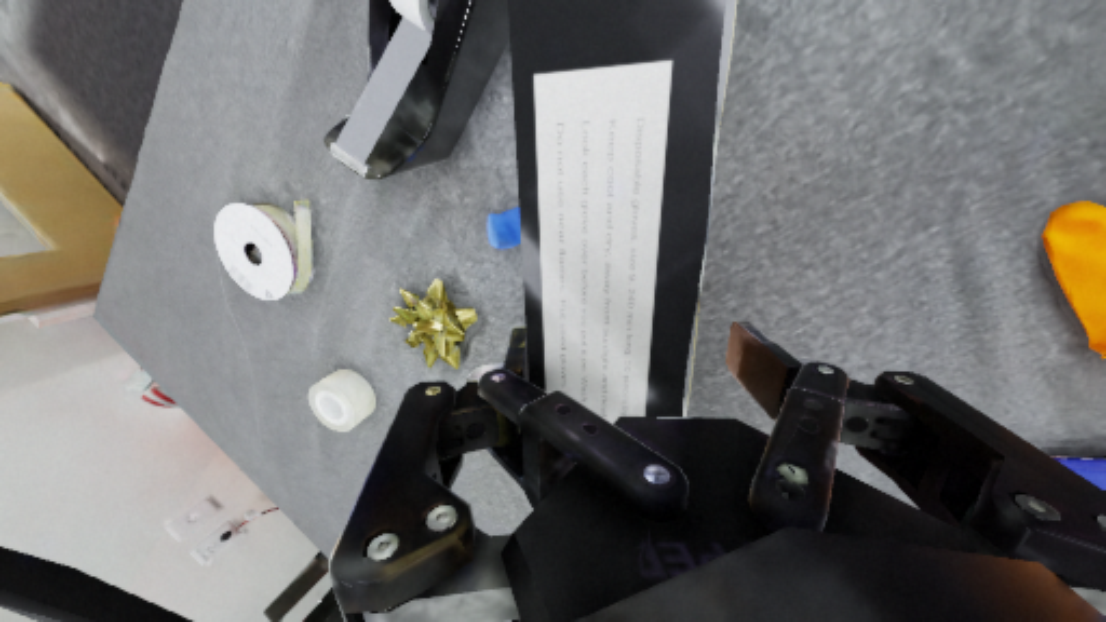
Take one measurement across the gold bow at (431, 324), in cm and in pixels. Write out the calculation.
Actual size ~ 4.6 cm
Opposite edges: (412, 347), (451, 302)
Size in pixels = sqrt((451 - 412)**2 + (347 - 302)**2) = 60 px
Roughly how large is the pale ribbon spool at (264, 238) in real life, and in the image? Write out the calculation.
Actual size ~ 8.2 cm
Opposite edges: (263, 203), (266, 300)
Size in pixels = sqrt((266 - 263)**2 + (300 - 203)**2) = 97 px
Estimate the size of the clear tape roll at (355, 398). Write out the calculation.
Actual size ~ 5.9 cm
Opposite edges: (317, 418), (366, 381)
Size in pixels = sqrt((366 - 317)**2 + (418 - 381)**2) = 61 px
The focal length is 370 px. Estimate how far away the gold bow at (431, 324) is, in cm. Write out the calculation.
Depth = focal length * actual size / size in pixels = 370 * 4.6 / 60 = 28.4 cm
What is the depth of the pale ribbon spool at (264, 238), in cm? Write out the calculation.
Depth = focal length * actual size / size in pixels = 370 * 8.2 / 97 = 31.3 cm
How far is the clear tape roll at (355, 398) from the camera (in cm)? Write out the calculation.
Depth = focal length * actual size / size in pixels = 370 * 5.9 / 61 = 35.8 cm
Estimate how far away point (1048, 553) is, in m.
0.063
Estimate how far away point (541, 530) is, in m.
0.067
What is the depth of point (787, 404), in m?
0.089
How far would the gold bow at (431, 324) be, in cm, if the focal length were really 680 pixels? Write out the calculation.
Depth = focal length * actual size / size in pixels = 680 * 4.6 / 60 = 52.1 cm
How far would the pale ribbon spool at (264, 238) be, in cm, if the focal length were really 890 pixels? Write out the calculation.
Depth = focal length * actual size / size in pixels = 890 * 8.2 / 97 = 75.2 cm
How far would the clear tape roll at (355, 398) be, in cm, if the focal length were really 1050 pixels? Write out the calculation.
Depth = focal length * actual size / size in pixels = 1050 * 5.9 / 61 = 101.6 cm
